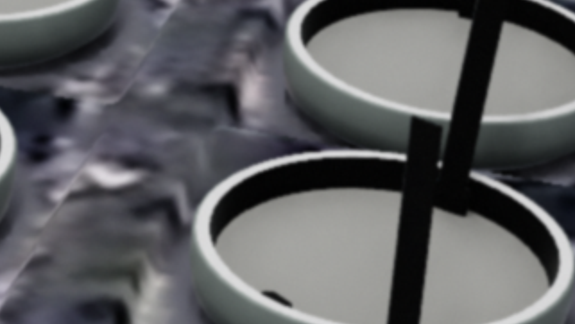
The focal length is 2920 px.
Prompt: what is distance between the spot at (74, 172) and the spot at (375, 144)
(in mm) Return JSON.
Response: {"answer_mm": 42}

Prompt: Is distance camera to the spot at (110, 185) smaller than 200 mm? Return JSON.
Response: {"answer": false}

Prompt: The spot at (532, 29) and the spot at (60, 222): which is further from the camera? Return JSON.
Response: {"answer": "spot at (532, 29)"}

